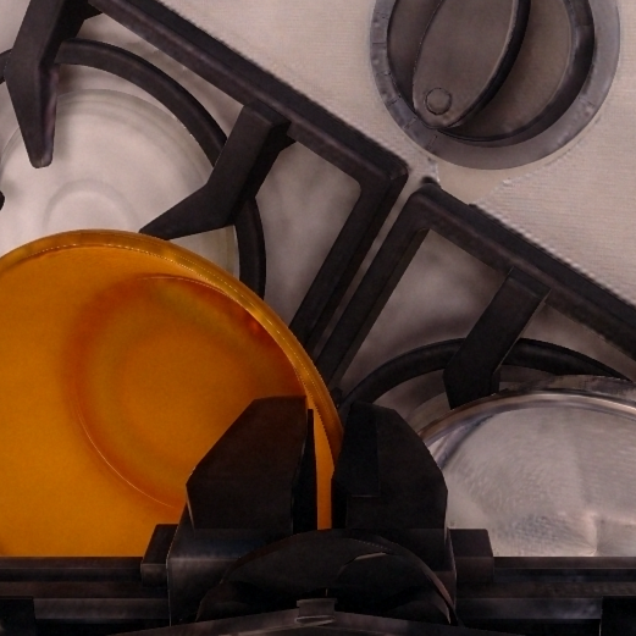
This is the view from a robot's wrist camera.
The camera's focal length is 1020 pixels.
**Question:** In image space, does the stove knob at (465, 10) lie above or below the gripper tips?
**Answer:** In the frame, the stove knob at (465, 10) is above the gripper tips.

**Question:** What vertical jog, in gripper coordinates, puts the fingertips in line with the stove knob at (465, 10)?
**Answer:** Move the gripper 0.074m up.

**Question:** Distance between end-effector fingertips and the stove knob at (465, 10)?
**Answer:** It's 0.102m.

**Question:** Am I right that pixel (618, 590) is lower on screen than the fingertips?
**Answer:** Yes.

